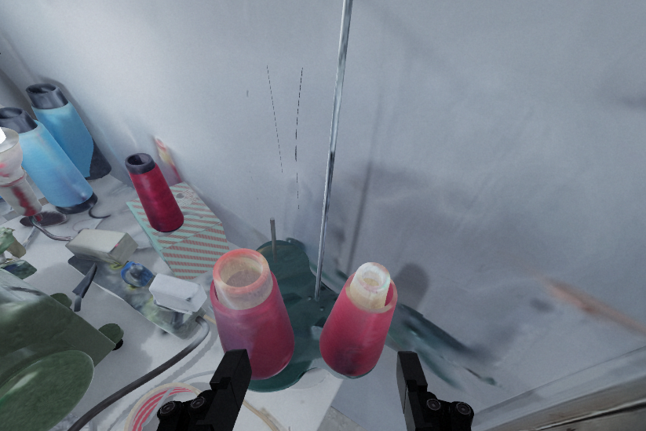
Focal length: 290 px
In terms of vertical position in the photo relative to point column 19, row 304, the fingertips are further down.
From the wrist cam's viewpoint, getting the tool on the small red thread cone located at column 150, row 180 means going up.
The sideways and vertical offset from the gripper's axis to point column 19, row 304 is 12.4 in left and 2.6 in down.
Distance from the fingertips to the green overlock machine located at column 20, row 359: 13.5 in.
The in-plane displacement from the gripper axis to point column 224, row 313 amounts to 3.4 in left and 1.5 in down.
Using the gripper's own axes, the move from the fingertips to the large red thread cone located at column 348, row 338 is 0.6 in right, 3.7 in down and 4.7 in forward.
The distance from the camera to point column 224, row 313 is 9.0 in.
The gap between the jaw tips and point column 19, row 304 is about 13.8 in.
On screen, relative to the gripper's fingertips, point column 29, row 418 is lower.
